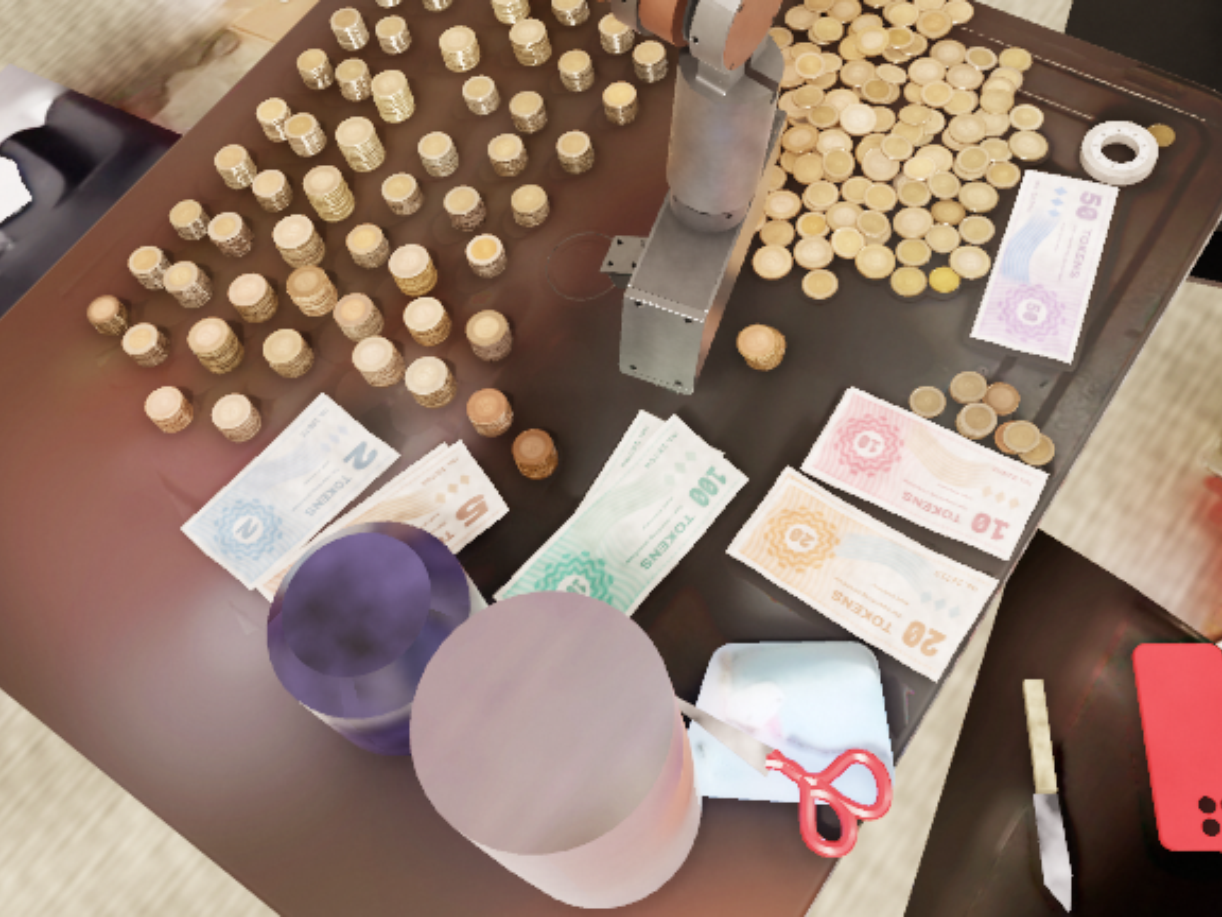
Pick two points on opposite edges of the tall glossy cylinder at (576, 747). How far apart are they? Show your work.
Physical span ~ 11.2 cm
Edge pixels: (428, 797), (680, 713)
Apparent span = sqrt((680 - 428)**2 + (797 - 713)**2) = 266 px
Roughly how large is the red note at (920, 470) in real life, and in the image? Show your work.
Physical span ~ 13.5 cm
Edge pixels: (827, 428), (1028, 519)
Apparent span = sqrt((1028 - 827)**2 + (519 - 428)**2) = 221 px
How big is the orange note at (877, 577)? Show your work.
Physical span ~ 14.1 cm
Edge pixels: (764, 511), (967, 631)
Apparent span = sqrt((967 - 764)**2 + (631 - 511)**2) = 236 px
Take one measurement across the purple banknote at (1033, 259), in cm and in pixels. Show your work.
Physical span ~ 6.4 cm
Edge pixels: (999, 250), (1094, 276)
Apparent span = sqrt((1094 - 999)**2 + (276 - 250)**2) = 98 px
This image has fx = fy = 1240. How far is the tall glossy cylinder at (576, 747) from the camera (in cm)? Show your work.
Depth = focal length * physical span / apparent span = 1240 * 11.2 / 266 = 52.2 cm
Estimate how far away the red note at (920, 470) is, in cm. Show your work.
Depth = focal length * physical span / apparent span = 1240 * 13.5 / 221 = 75.7 cm
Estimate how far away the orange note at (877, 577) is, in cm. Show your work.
Depth = focal length * physical span / apparent span = 1240 * 14.1 / 236 = 74.1 cm
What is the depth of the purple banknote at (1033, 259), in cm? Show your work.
Depth = focal length * physical span / apparent span = 1240 * 6.4 / 98 = 81.0 cm
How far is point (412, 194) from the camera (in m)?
0.902
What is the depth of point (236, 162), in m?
0.930
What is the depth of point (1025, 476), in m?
0.764
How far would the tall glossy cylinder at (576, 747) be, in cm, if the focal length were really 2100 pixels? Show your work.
Depth = focal length * physical span / apparent span = 2100 * 11.2 / 266 = 88.4 cm
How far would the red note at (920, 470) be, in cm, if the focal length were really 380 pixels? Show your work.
Depth = focal length * physical span / apparent span = 380 * 13.5 / 221 = 23.2 cm
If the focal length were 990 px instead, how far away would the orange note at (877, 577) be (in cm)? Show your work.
Depth = focal length * physical span / apparent span = 990 * 14.1 / 236 = 59.1 cm
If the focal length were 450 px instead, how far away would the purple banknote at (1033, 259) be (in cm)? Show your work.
Depth = focal length * physical span / apparent span = 450 * 6.4 / 98 = 29.4 cm
